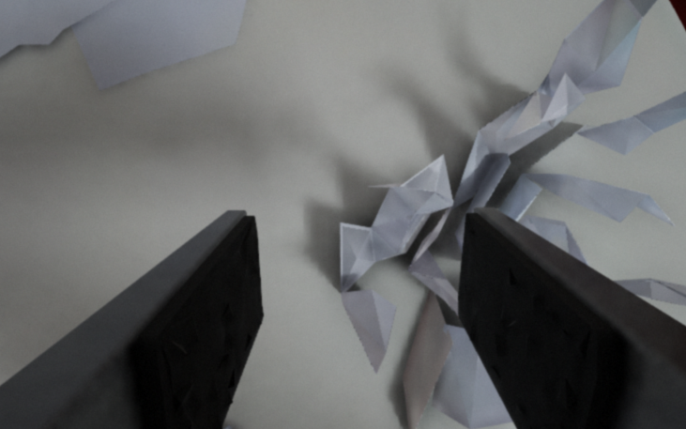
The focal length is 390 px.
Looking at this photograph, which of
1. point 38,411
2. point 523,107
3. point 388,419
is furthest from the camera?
point 388,419

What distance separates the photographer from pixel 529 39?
197 mm

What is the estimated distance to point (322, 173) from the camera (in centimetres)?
19.5

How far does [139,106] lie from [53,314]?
111 mm

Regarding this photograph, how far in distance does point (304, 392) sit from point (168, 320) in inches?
6.48

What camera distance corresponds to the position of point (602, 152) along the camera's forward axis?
0.193 metres

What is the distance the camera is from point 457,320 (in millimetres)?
189

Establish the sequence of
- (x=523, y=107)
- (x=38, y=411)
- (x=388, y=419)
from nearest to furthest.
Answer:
(x=38, y=411) → (x=523, y=107) → (x=388, y=419)

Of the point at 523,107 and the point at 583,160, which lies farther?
the point at 583,160

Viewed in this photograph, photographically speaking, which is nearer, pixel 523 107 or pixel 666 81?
pixel 523 107

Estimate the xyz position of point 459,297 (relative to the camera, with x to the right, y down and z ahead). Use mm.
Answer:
(25, 17, 82)

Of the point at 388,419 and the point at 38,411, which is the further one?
the point at 388,419

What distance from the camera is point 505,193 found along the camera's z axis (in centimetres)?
19.3

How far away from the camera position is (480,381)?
0.510ft

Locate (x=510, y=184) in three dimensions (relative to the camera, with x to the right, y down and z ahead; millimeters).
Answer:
(83, -15, 193)

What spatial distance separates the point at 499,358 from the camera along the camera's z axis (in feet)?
0.203

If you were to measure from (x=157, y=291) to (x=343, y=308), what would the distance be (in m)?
0.150

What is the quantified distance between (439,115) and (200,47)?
126 mm

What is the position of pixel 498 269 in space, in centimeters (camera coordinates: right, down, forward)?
(2.4, 0.9, 6.1)

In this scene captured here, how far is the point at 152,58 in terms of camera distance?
199mm

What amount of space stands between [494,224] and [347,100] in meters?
0.142

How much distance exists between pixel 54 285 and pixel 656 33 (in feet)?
1.071

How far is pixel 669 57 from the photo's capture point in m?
0.196
